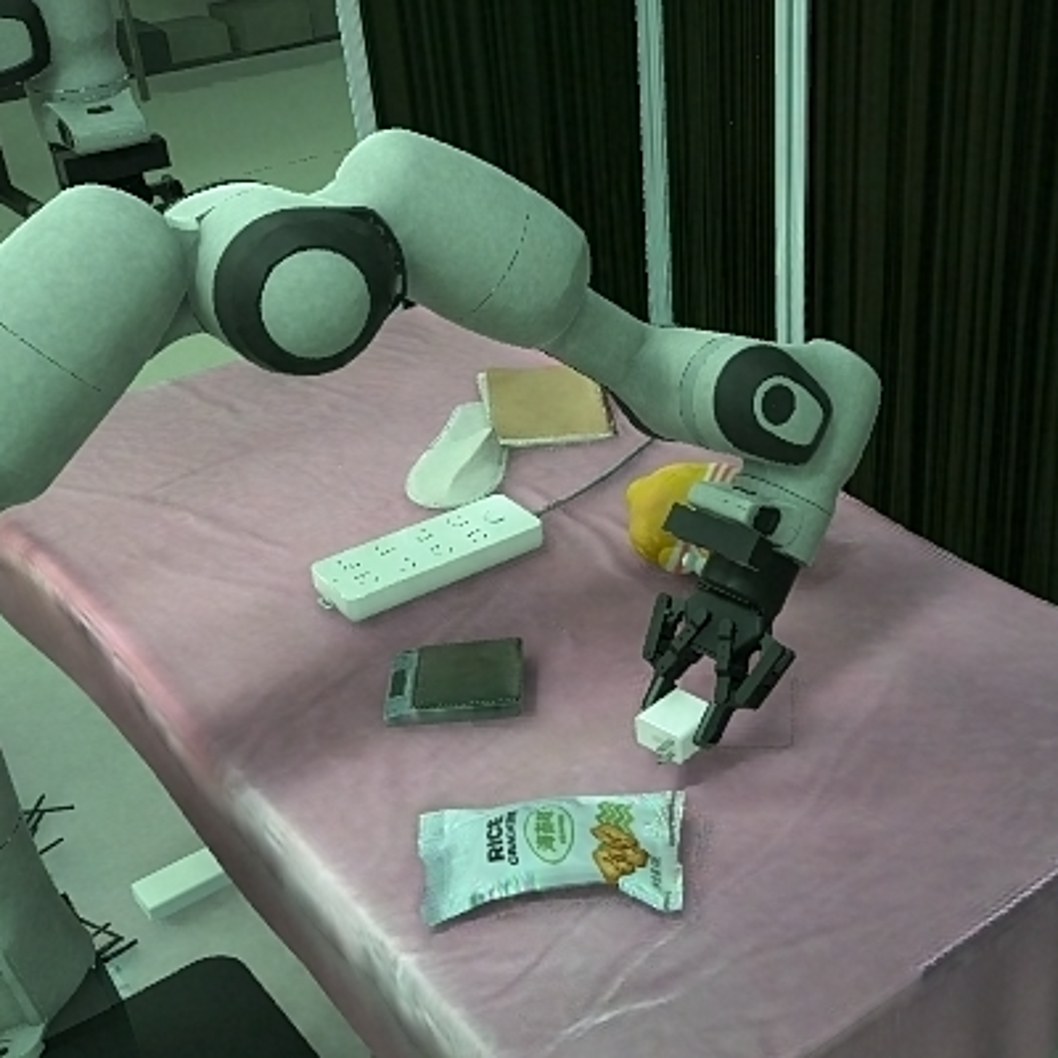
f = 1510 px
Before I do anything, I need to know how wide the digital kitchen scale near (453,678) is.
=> 0.12 meters
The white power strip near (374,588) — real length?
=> 0.25 meters
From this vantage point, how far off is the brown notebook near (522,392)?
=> 1.92 meters
